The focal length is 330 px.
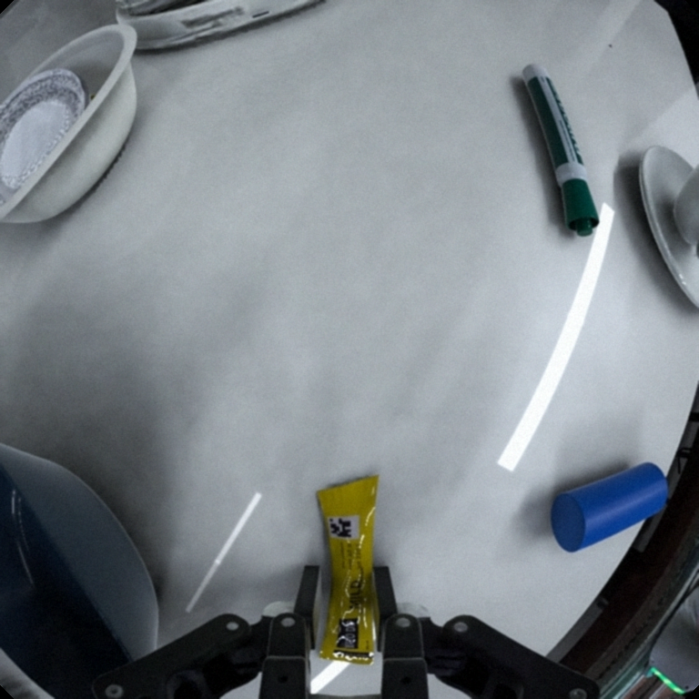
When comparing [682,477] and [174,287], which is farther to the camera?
[682,477]

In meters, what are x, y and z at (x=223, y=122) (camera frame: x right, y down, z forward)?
(-0.070, -0.125, 0.146)

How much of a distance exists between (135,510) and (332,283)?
149 millimetres

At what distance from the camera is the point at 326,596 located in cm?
12.8

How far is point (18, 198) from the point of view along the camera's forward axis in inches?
3.47

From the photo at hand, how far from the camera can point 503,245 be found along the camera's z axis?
0.140 meters

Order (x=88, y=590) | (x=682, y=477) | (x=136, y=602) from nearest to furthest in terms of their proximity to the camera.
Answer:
(x=88, y=590) < (x=136, y=602) < (x=682, y=477)

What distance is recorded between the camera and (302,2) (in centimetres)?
14.4

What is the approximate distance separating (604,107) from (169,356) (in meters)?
0.325

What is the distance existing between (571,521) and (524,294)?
0.349 feet

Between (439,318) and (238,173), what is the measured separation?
0.118m

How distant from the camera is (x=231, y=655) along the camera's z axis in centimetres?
7.2

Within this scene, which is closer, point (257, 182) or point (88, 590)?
point (88, 590)

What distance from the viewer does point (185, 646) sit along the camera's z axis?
63 millimetres

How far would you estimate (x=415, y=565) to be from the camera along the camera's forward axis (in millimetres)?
129

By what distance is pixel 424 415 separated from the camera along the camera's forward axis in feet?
0.441

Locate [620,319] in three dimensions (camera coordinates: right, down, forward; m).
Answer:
(0.144, -0.016, 0.137)
